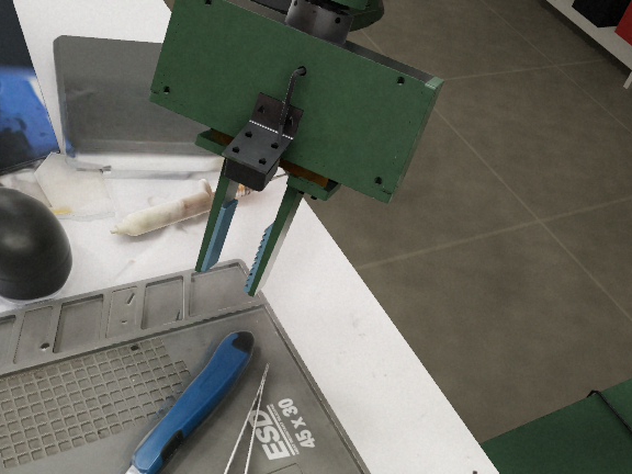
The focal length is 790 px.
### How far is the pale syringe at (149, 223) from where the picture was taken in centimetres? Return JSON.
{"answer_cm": 61}

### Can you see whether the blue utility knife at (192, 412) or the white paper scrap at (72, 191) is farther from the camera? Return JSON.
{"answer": "white paper scrap"}

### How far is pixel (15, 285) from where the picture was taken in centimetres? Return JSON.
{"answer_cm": 54}

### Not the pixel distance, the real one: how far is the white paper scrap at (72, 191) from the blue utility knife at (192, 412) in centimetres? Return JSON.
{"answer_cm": 23}

